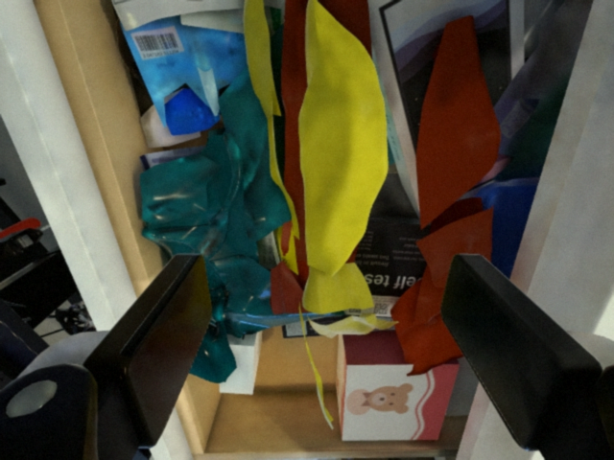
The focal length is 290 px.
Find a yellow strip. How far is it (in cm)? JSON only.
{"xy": [350, 161], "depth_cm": 14.5}
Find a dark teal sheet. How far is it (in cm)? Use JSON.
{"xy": [235, 198], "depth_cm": 23.1}
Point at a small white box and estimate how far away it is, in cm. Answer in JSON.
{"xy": [249, 363], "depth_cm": 30.4}
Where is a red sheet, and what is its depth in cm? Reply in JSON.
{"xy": [465, 158], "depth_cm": 19.3}
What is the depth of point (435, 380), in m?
0.312
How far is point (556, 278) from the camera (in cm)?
14.4
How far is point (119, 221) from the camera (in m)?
0.229
